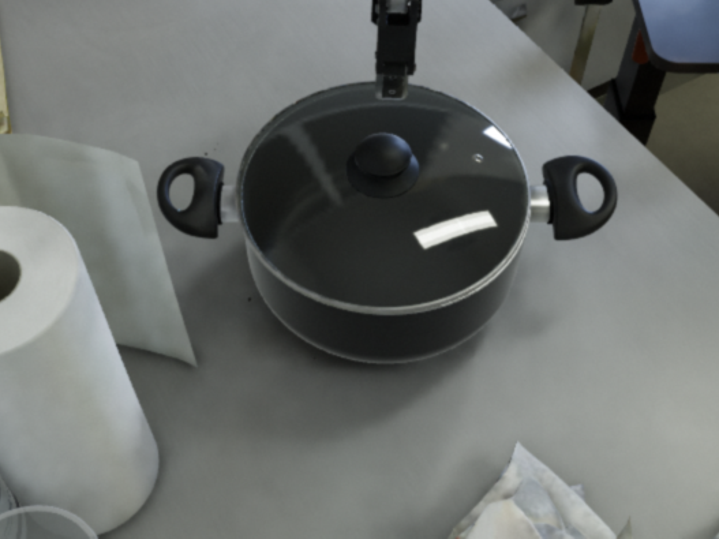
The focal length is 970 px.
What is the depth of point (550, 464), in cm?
76.8
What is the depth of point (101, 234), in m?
0.719
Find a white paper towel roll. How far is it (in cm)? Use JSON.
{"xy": [66, 289], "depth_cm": 56.2}
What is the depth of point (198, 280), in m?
0.897
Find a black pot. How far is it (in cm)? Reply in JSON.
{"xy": [330, 336], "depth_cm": 78.5}
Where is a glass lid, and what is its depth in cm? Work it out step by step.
Location: (311, 191)
Edge pixels: (234, 197), (530, 197)
Apparent size = 530 - 234 = 296 px
Actual size ≈ 24.6 cm
Distance from the camera = focal length * actual size / apparent size = 970 * 24.6 / 296 = 80.6 cm
